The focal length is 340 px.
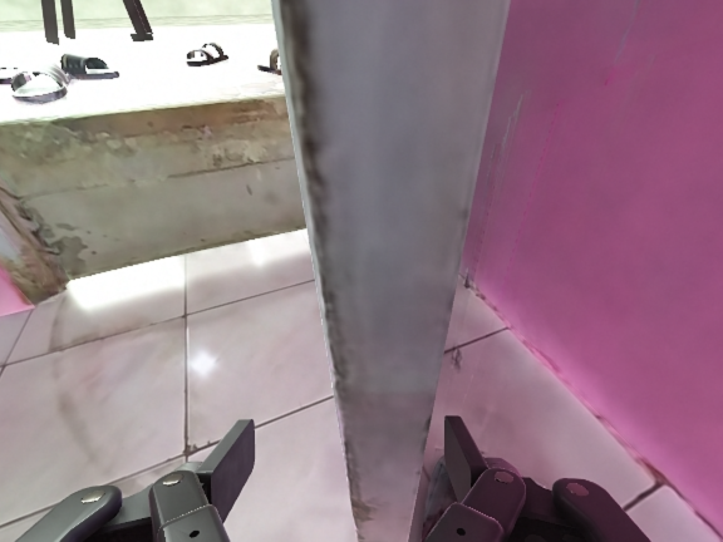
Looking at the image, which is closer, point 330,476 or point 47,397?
point 330,476

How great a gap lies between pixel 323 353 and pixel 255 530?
0.271 m

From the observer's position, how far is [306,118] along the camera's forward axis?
63 millimetres

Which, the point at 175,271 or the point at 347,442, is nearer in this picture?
the point at 347,442

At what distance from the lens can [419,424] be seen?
13.3 cm

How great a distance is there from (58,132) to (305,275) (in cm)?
55.2

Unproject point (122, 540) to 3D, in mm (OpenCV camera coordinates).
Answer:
(-63, 71, 91)

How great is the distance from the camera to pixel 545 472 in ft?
1.478

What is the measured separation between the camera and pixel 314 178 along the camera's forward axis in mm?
70

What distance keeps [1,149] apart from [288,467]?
786mm

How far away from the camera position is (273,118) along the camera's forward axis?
799 millimetres

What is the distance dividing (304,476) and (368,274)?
47.7cm

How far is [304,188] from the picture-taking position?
72 millimetres

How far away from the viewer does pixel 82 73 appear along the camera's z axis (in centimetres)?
101.7

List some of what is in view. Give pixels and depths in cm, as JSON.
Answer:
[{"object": "slide sandal", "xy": [43, 87], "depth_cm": 85.1}, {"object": "door", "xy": [369, 68], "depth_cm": 5.7}]

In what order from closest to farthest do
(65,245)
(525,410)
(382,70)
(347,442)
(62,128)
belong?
(382,70)
(347,442)
(525,410)
(62,128)
(65,245)

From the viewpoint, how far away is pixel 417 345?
0.103 m

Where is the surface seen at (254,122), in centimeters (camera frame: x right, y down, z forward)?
(-24.7, -34.4, 78.7)
